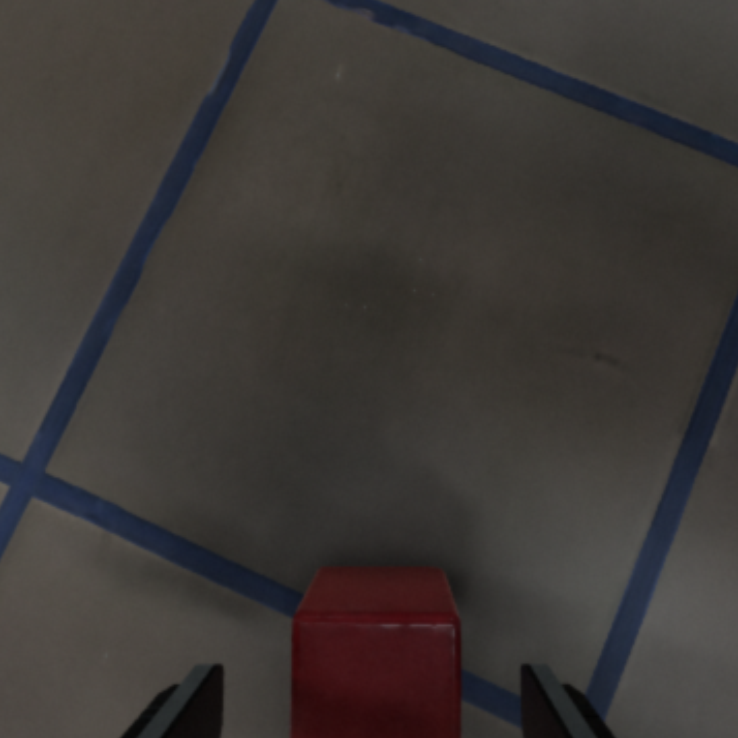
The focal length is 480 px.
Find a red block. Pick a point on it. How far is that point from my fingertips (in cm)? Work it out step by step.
Where the fingertips would meet: pixel (373, 686), depth ≈ 14.2 cm
Red block: pixel (350, 703), depth ≈ 13.5 cm
Forward = object depth − fingertip depth = 13.5 − 14.2 = -0.7 cm
Right of the fingertips ≈ -0.6 cm
Down from the fingertips ≈ 0.0 cm
Total distance = √(forward² + right² + down²) = √((-0.7)² + (-0.6)² + 0.0²) = 0.9 cm
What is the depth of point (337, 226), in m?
0.200
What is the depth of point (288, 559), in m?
0.187
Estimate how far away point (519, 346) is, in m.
0.194
